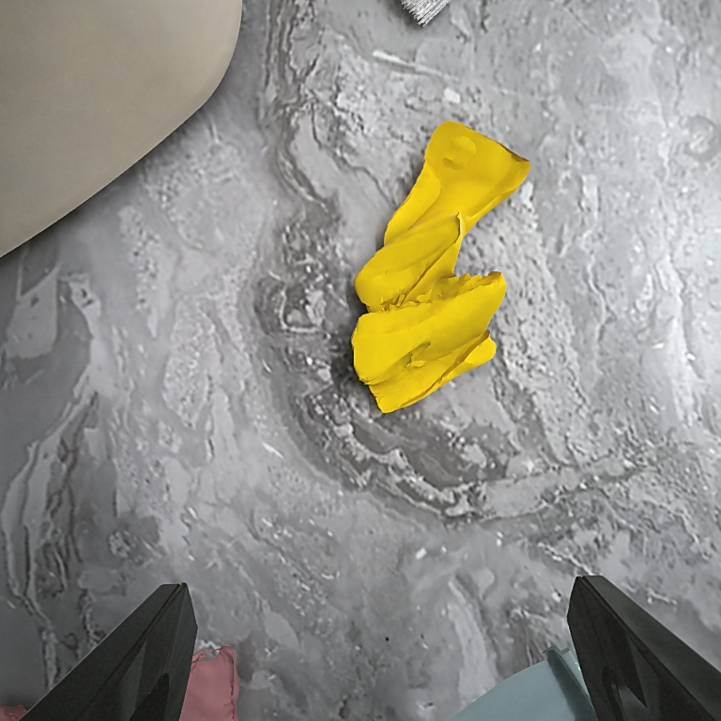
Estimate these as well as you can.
Along the camera's viewing axis, the yellow paper scrap at x=406, y=321 is 13.8 cm out.
The range from the camera to pixel x=181, y=356 is 16.2 cm.
Depth-wise, of pixel x=225, y=212 and pixel x=606, y=655, the nearer is pixel x=606, y=655.
The estimated distance from pixel x=81, y=716 to the yellow paper scrap at x=406, y=321 is 11.0 cm.
The estimated distance from pixel x=606, y=655 to pixel x=11, y=501 is 19.5 cm.
